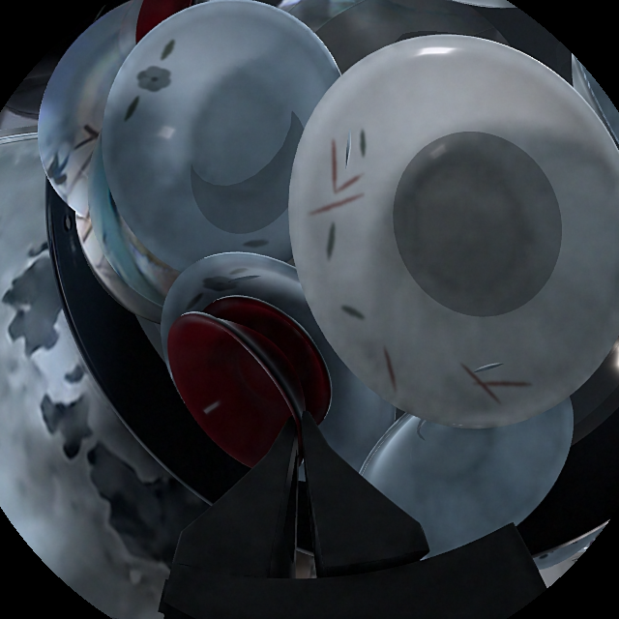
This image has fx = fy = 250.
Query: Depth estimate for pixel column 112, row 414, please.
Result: About 17.5 cm.
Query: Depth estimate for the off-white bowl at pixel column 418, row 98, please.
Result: About 6.9 cm.
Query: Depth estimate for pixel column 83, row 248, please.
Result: About 14.7 cm.
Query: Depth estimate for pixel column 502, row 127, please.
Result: About 6.9 cm.
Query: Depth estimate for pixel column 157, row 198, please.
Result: About 13.6 cm.
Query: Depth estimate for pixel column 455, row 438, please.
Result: About 13.8 cm.
